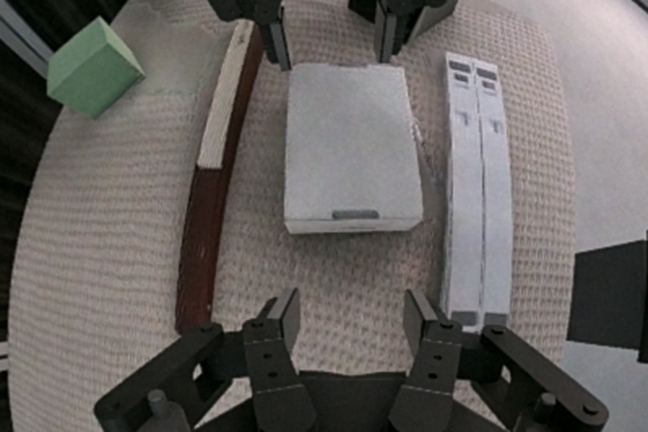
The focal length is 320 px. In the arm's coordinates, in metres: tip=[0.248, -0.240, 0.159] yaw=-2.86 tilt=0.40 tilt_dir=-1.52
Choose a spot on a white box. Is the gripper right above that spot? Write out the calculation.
White box: at (333, 182)
Spot straight below the gripper: (340, 304)
Offset right in the image ≈ -0.008 m
Offset up in the image ≈ 0.080 m
Image right, in the arm's axes = (cos(yaw), sin(yaw)) = (cos(-2.86), sin(-2.86)) = (-0.961, -0.278)
Image up, in the arm's axes = (-sin(yaw), cos(yaw)) = (0.278, -0.961)
Move = offset right × image right + offset up × image up = -0.008 × (-0.961, -0.278) + 0.080 × (0.278, -0.961) = (0.030, -0.075) m
New position = tip + move = (0.248, -0.240) + (0.030, -0.075) = (0.278, -0.315) m
Length of the move = √(0.030² + (-0.075)²) = 0.081 m
Lined up (within 0.02 m)? 0.081 ≥ 0.02, so no
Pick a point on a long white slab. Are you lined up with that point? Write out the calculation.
Long white slab: at (476, 242)
Spot straight below the gripper: (340, 304)
Offset right in the image ≈ 0.106 m
Offset up in the image ≈ 0.047 m
Image right, in the arm's axes = (cos(yaw), sin(yaw)) = (cos(-2.86), sin(-2.86)) = (-0.961, -0.278)
Image up, in the arm's axes = (-sin(yaw), cos(yaw)) = (0.278, -0.961)
Move = offset right × image right + offset up × image up = 0.106 × (-0.961, -0.278) + 0.047 × (0.278, -0.961) = (-0.089, -0.075) m
New position = tip + move = (0.248, -0.240) + (-0.089, -0.075) = (0.159, -0.315) m
Length of the move = √((-0.089)² + (-0.075)²) = 0.116 m
Lined up (within 0.02 m)? 0.116 ≥ 0.02, so no
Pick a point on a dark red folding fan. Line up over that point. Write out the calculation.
Dark red folding fan: at (220, 116)
Spot straight below the gripper: (340, 304)
Offset right in the image ≈ -0.103 m
Offset up in the image ≈ 0.149 m
Image right, in the arm's axes = (cos(yaw), sin(yaw)) = (cos(-2.86), sin(-2.86)) = (-0.961, -0.278)
Image up, in the arm's axes = (-sin(yaw), cos(yaw)) = (0.278, -0.961)
Move = offset right × image right + offset up × image up = -0.103 × (-0.961, -0.278) + 0.149 × (0.278, -0.961) = (0.140, -0.115) m
New position = tip + move = (0.248, -0.240) + (0.140, -0.115) = (0.388, -0.355) m
Length of the move = √(0.140² + (-0.115)²) = 0.181 m
Lined up already (within 0.02 m)? 0.181 ≥ 0.02, so no
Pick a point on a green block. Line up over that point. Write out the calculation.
Green block: at (85, 60)
Spot straight below the gripper: (340, 304)
Offset right in the image ≈ -0.233 m
Offset up in the image ≈ 0.199 m
Image right, in the arm's axes = (cos(yaw), sin(yaw)) = (cos(-2.86), sin(-2.86)) = (-0.961, -0.278)
Image up, in the arm's axes = (-sin(yaw), cos(yaw)) = (0.278, -0.961)
Move = offset right × image right + offset up × image up = -0.233 × (-0.961, -0.278) + 0.199 × (0.278, -0.961) = (0.279, -0.126) m
New position = tip + move = (0.248, -0.240) + (0.279, -0.126) = (0.527, -0.366) m
Length of the move = √(0.279² + (-0.126)²) = 0.306 m
Lined up already (within 0.02 m)? 0.306 ≥ 0.02, so no
